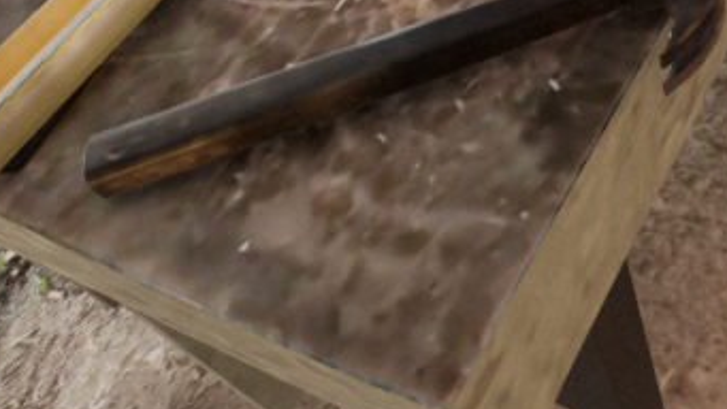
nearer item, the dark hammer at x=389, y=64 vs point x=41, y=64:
the dark hammer at x=389, y=64
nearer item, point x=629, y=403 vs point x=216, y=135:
point x=216, y=135
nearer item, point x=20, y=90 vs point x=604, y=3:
point x=604, y=3
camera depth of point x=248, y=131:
43 centimeters
